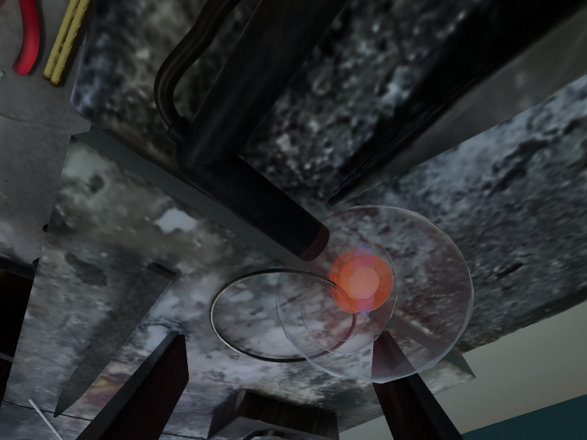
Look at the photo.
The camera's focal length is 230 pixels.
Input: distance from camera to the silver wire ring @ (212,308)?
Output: 9.1 centimeters
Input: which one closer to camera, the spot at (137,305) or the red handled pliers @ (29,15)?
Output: the spot at (137,305)
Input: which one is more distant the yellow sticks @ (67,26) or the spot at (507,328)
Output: the yellow sticks @ (67,26)
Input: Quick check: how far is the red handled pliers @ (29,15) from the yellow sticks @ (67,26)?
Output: 3.2 centimeters
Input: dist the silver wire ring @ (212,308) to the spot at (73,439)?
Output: 21.1 centimeters
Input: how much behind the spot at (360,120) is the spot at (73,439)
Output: 11.1 centimeters
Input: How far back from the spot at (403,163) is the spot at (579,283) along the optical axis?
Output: 3.5 centimeters
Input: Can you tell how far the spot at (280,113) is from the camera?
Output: 6.3 centimeters
